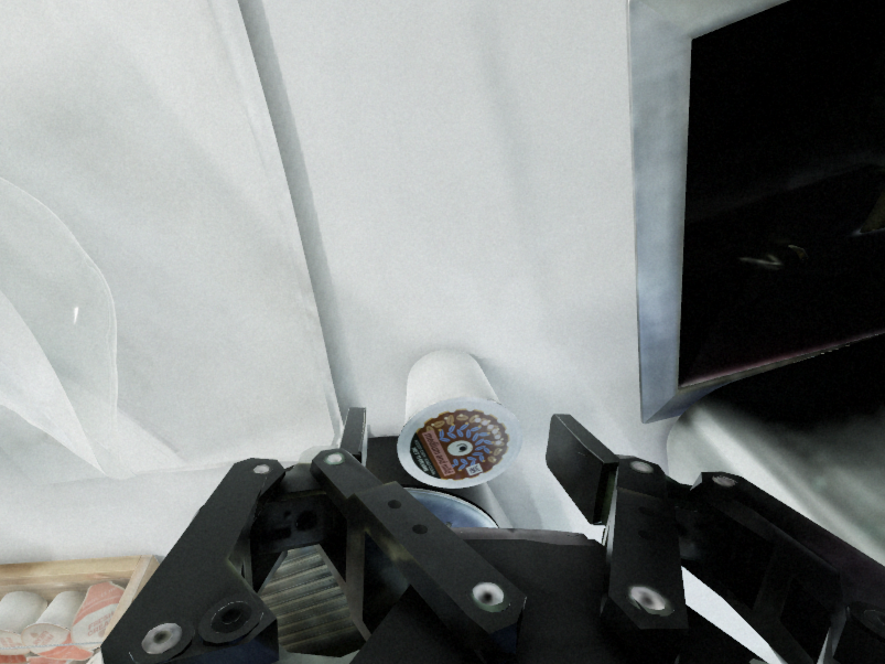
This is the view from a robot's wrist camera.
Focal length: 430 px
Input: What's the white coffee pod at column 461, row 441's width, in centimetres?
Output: 4.8 centimetres.
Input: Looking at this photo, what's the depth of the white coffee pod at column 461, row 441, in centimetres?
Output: 16.9 centimetres.
